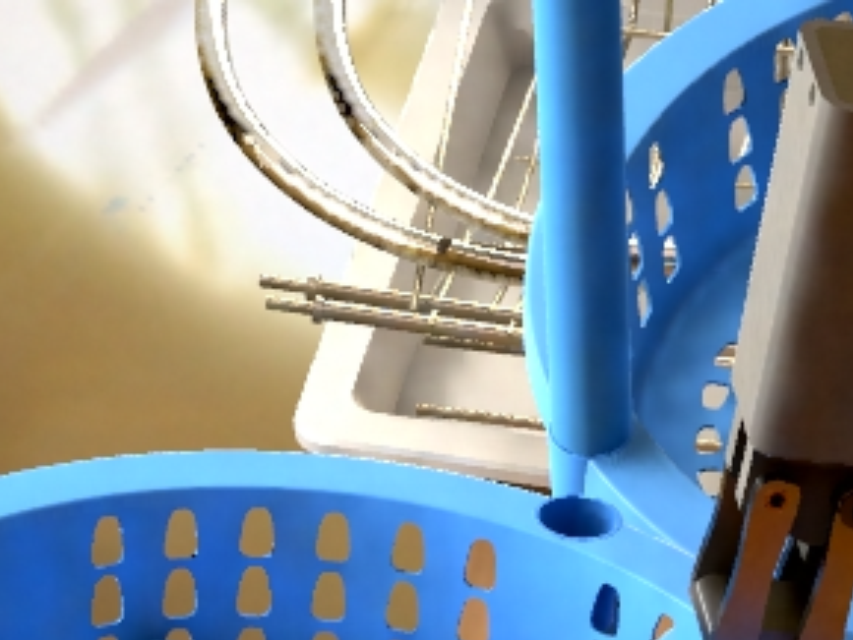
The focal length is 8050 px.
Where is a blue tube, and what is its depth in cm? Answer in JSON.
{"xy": [591, 393], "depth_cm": 206.9}
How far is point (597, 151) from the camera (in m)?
2.010
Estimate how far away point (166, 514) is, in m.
2.011
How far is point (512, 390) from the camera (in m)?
2.574
